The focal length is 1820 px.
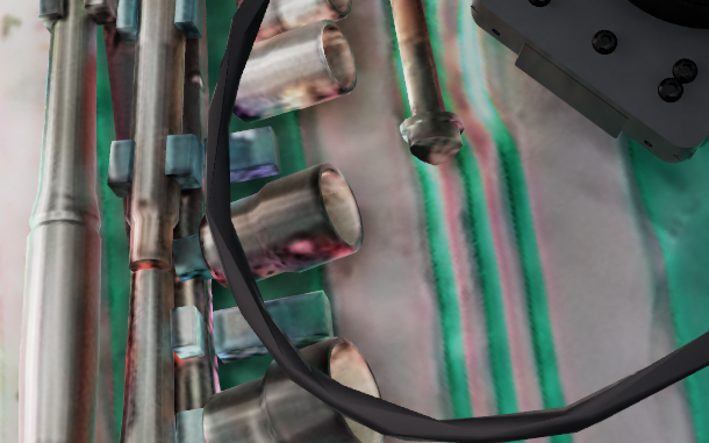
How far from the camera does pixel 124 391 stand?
0.509 metres

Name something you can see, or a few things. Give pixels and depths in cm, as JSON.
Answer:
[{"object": "long bolt", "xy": [434, 134], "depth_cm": 52.3}]

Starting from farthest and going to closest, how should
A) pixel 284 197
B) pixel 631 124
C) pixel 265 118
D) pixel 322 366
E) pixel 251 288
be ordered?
pixel 265 118 → pixel 284 197 → pixel 322 366 → pixel 631 124 → pixel 251 288

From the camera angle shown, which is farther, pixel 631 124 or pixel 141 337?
pixel 141 337

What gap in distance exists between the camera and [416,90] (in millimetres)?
539

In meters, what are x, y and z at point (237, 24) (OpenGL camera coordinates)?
(-0.028, 0.047, -0.436)

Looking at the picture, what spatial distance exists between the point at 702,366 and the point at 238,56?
16.3 cm

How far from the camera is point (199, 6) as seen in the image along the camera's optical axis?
0.556 metres

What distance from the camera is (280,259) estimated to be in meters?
0.514

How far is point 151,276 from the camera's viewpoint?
521 mm

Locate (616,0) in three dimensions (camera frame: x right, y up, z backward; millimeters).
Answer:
(62, 52, -431)

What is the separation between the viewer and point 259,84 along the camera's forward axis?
537 mm

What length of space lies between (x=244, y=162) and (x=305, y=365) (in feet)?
0.580

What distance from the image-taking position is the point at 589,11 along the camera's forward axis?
43.0 cm

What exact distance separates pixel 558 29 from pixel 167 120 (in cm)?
15.1

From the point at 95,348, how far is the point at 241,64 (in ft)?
0.415

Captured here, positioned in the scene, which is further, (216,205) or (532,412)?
(216,205)

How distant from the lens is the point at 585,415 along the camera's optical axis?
12.47 inches
